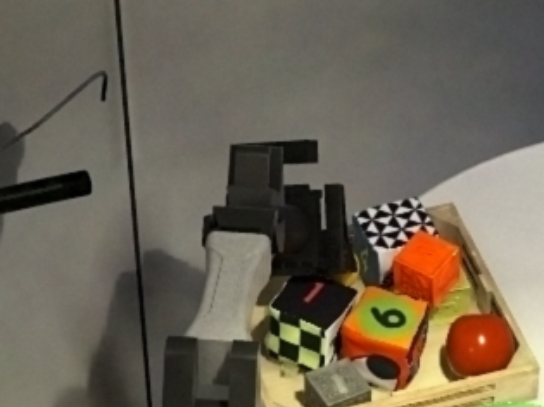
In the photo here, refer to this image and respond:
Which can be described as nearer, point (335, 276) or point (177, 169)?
point (335, 276)

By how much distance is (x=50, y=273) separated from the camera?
299.5cm

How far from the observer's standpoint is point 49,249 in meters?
2.97

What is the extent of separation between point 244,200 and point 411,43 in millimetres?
694

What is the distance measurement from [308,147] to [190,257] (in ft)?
1.91

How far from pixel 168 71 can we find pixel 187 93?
0.05m

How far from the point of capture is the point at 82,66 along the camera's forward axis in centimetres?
282.3

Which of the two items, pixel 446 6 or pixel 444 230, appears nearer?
pixel 444 230

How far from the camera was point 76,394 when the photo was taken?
3155mm

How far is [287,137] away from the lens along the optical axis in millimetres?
3102

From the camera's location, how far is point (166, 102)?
293.8cm

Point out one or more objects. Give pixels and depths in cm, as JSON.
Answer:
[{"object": "red toy apple", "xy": [493, 342], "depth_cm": 258.3}, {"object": "orange cube", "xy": [380, 318], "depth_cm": 260.2}, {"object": "grey cube", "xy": [337, 383], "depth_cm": 256.7}]

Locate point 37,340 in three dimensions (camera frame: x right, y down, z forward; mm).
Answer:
(-299, 175, 3052)

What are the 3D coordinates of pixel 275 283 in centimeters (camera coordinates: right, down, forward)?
(0.4, 9.3, 276.0)

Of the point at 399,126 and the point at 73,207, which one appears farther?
the point at 399,126

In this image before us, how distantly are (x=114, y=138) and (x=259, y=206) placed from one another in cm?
45.6

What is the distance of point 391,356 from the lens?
258.8cm

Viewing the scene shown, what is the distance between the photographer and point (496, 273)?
276.9 cm
